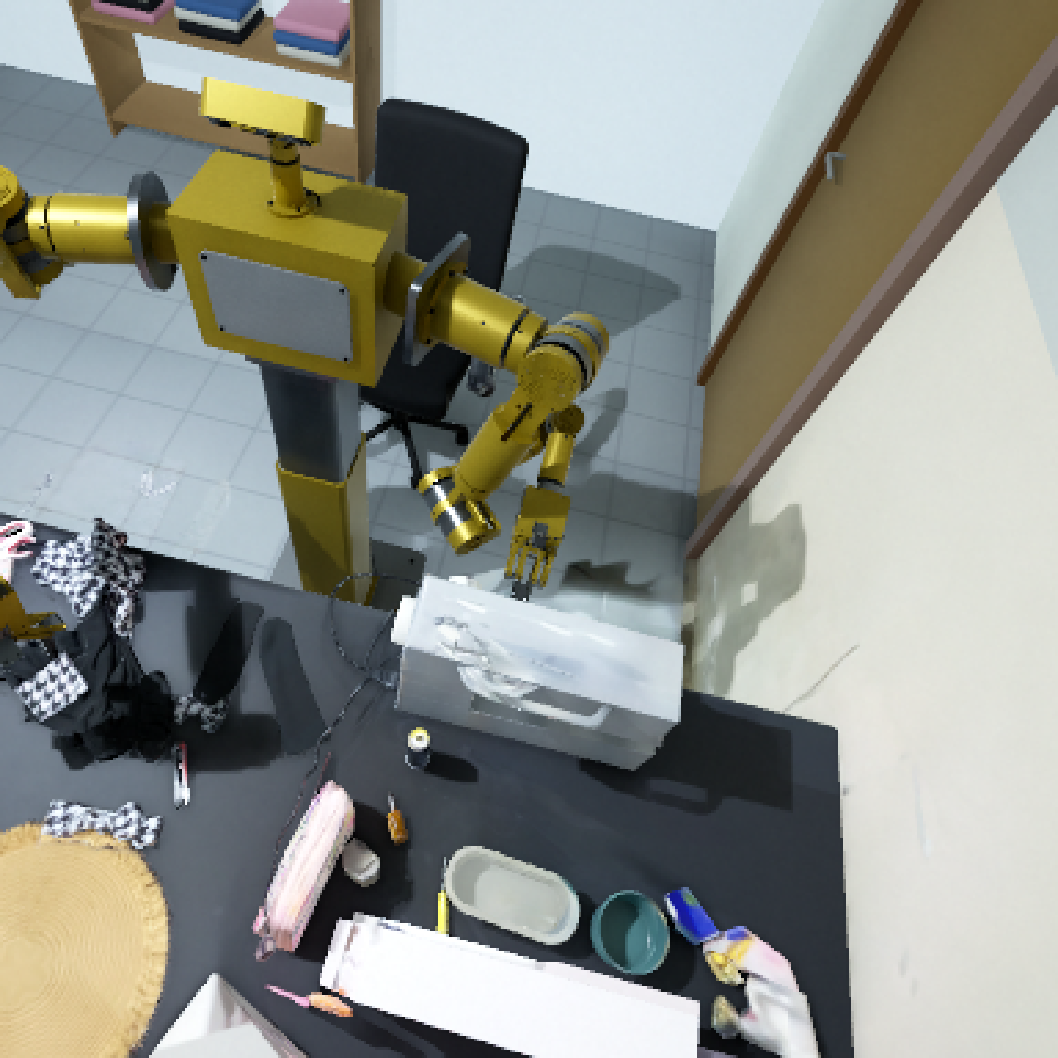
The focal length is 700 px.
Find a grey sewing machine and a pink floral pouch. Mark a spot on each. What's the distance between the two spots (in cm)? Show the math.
Grey sewing machine: at (626, 717), depth ~ 97.7 cm
Pink floral pouch: at (326, 830), depth ~ 95.4 cm
Offset in the image plane ~ 44.2 cm
Depth offset = 97.7 - 95.4 = 2.3 cm
Straight-line distance = sqrt(offset in the image plane**2 + depth offset**2) = sqrt(44.2**2 + 2.3**2) = 44.3 cm
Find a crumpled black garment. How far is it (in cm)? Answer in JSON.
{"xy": [114, 695], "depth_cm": 115.2}
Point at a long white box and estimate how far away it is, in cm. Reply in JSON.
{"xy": [571, 998], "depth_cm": 79.1}
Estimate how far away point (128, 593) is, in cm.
122.7
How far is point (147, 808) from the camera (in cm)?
107.5
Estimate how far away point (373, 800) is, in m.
1.114
